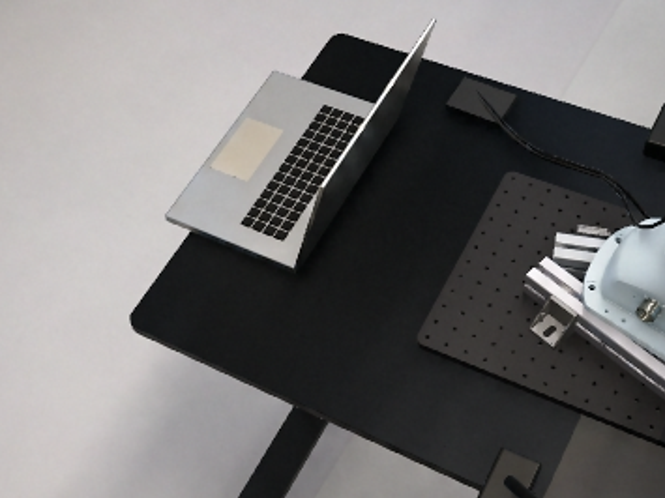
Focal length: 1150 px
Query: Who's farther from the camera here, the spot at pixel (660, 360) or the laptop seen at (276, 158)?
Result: The laptop seen at (276, 158).
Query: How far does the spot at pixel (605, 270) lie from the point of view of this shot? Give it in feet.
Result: ~4.6 ft.
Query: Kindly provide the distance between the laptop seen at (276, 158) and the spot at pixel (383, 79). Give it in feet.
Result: ~0.7 ft.
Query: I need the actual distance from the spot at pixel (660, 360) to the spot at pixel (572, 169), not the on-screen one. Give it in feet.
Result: ~1.1 ft.
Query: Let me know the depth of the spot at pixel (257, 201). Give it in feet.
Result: ~5.2 ft.
